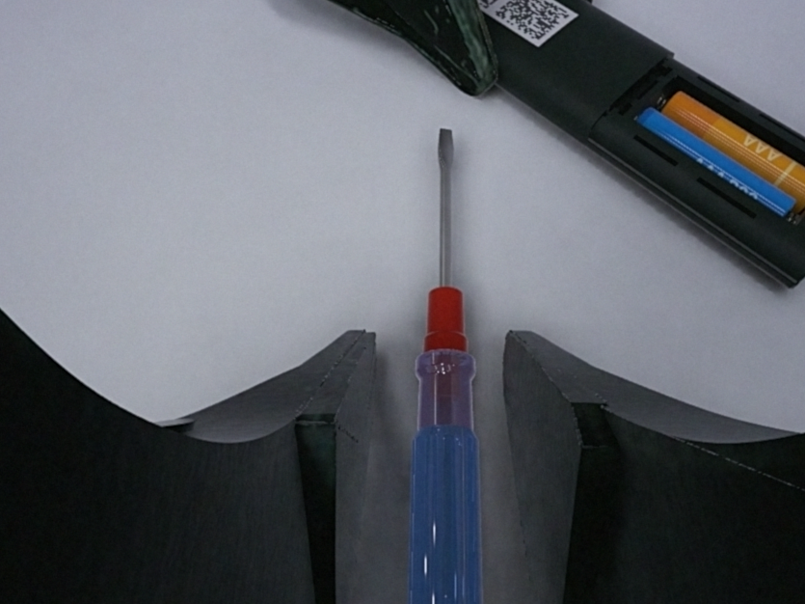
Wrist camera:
How far ahead of the fingertips is the point at (601, 6), measured along the gripper's pointing direction? Use cm.
Answer:
12.1 cm
How far apart sideways are the gripper tips and the point at (601, 6), and in what direction? Use cm.
Answer:
5.5 cm right
Robot self-check: advance 5 cm in gripper direction; still short of the point at (61, 16)?
Answer:
Yes
Which way, and how far, should the hand shift sideways to be centered on the point at (61, 16)? Use cm.
Answer:
12.4 cm left
